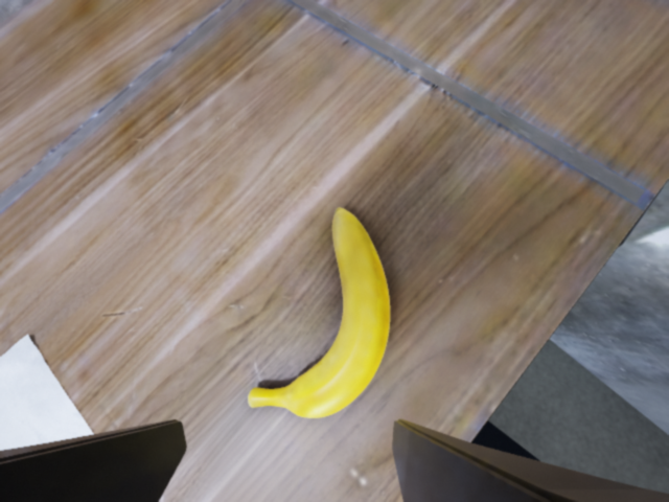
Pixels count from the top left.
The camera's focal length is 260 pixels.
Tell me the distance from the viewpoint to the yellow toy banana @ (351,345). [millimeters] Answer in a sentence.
The distance from the camera to the yellow toy banana @ (351,345) is 178 mm.
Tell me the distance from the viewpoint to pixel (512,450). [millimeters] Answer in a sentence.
The distance from the camera to pixel (512,450) is 346 mm.
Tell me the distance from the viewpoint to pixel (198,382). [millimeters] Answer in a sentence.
The distance from the camera to pixel (198,382) is 215 mm.
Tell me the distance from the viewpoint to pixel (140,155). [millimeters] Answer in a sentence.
The distance from the camera to pixel (140,155) is 281 mm.
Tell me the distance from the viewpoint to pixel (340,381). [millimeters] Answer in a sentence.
The distance from the camera to pixel (340,381) is 173 mm.
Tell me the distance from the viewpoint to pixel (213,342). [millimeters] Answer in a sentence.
The distance from the camera to pixel (213,342) is 223 mm.
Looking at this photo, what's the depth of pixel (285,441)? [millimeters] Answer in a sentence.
The distance between the lens and pixel (285,441) is 198 mm.
